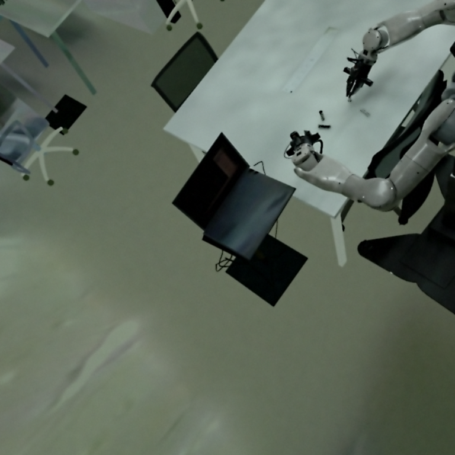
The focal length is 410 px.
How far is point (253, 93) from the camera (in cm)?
220.7
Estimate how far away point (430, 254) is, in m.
2.19
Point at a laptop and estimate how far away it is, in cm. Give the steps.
Position in the image: (209, 194)
Edge pixels: (193, 172), (271, 228)
Apparent size = sqrt((271 - 193)^2 + (228 - 172)^2) = 96 px
Physical size: about 39.0 cm
Depth = focal length * physical size / apparent size = 410 * 39.0 / 96 = 166.6 cm
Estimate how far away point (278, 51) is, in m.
2.27
